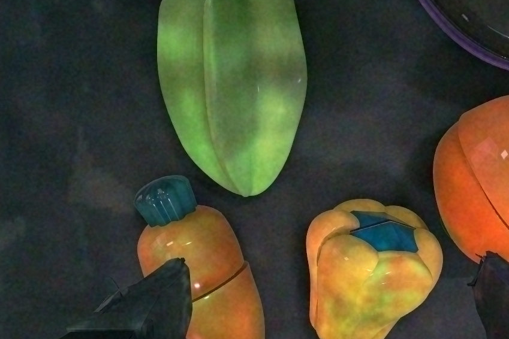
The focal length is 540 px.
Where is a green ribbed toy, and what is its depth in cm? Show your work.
Location: (247, 70)
Opposite edges: (161, 90), (306, 90)
Apparent span = 306 − 161 = 145 px
True span ≈ 4.9 cm
Depth = focal length × true span ÷ apparent span = 540 × 4.9 ÷ 145 = 18.2 cm
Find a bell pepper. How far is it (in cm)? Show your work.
Location: (350, 257)
Opposite edges: (310, 275), (441, 269)
Apparent span = √((441 − 310)² + (275 − 269)²) = 131 px
True span ≈ 4.8 cm
Depth = focal length × true span ÷ apparent span = 540 × 4.8 ÷ 131 = 19.8 cm
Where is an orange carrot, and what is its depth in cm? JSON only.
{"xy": [205, 254], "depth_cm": 19.5}
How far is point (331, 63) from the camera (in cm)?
20.6
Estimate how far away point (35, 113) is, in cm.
21.3
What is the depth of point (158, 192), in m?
0.19
